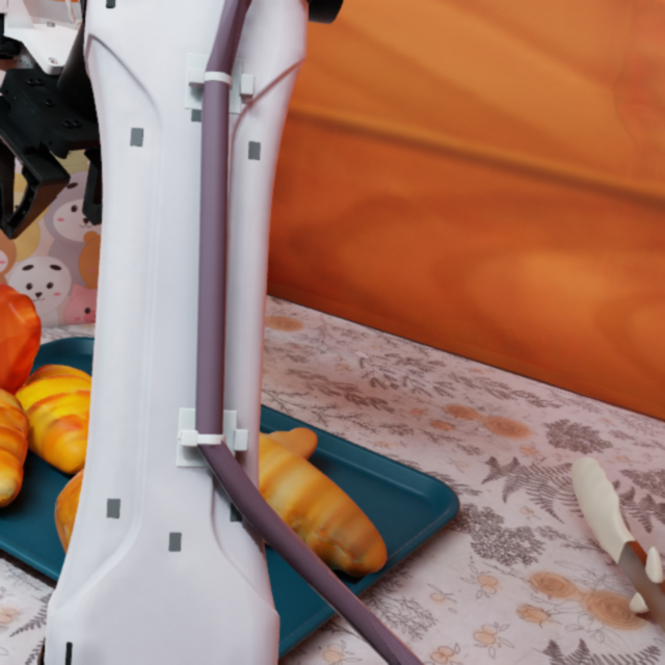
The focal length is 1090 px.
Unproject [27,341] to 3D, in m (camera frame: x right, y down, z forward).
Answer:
(-0.206, 0.006, 0.739)

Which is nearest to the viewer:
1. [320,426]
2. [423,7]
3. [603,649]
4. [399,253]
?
[603,649]

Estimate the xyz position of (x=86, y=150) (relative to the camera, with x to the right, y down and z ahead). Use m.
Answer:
(-0.146, -0.108, 0.647)

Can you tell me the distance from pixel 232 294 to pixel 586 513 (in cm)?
48.8

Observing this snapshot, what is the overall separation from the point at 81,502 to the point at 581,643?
0.42 meters

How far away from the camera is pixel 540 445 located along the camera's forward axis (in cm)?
89.1

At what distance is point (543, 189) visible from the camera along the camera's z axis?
1.03 metres

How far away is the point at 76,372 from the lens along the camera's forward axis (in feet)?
2.60

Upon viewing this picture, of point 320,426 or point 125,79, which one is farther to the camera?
point 320,426

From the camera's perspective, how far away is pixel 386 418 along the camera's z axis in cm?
89.8

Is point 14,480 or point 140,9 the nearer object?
point 140,9

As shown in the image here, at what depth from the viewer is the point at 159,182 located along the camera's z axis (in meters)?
0.30

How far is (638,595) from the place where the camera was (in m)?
0.67

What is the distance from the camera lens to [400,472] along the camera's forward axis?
2.582 ft

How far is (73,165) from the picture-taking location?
913mm

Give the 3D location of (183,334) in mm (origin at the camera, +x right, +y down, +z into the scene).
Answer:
(-41, 0, 299)

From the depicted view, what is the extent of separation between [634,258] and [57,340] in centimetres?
52.2

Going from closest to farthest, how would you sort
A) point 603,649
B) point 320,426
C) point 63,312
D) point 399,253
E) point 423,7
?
1. point 603,649
2. point 320,426
3. point 63,312
4. point 423,7
5. point 399,253

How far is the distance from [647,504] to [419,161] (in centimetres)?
42.6

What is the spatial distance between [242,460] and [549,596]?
0.43 meters

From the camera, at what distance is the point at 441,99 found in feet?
3.47

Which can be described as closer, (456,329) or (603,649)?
(603,649)

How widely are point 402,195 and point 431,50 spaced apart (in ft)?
0.48
